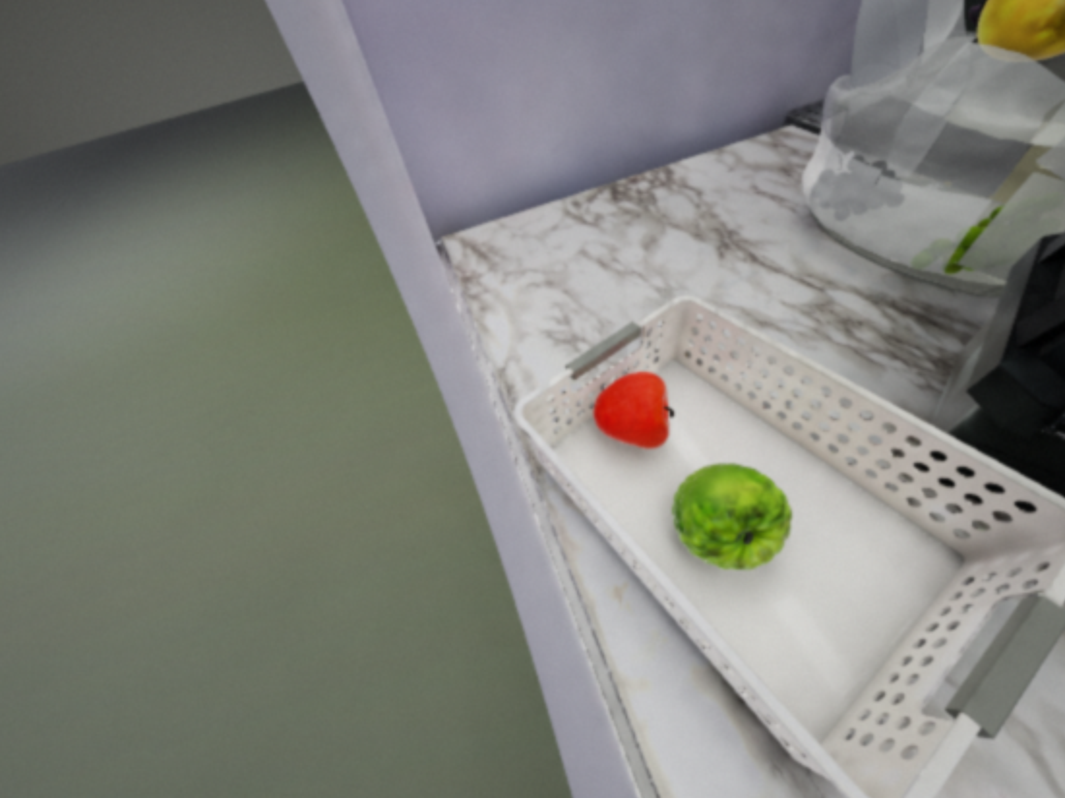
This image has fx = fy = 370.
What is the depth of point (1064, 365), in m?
0.209
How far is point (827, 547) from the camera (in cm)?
28.4
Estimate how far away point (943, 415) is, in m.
0.309
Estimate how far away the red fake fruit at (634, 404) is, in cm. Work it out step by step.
True span: about 6.1 cm
Edge pixels: (627, 443), (641, 372)
Span in pixels = sqrt((641 - 627)^2 + (443 - 372)^2) = 72 px
Distance = focal length * true span / span in pixels = 370 * 6.1 / 72 = 31.3 cm
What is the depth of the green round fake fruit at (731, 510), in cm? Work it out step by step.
True span: about 7.2 cm
Edge pixels: (731, 462), (731, 569)
Span in pixels = 569 - 462 = 107 px
Distance = focal length * true span / span in pixels = 370 * 7.2 / 107 = 24.9 cm
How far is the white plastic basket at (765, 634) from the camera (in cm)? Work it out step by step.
True span: about 21.4 cm
Edge pixels: (695, 644), (892, 402)
Span in pixels = sqrt((892 - 695)^2 + (644 - 402)^2) = 312 px
Distance = focal length * true span / span in pixels = 370 * 21.4 / 312 = 25.4 cm
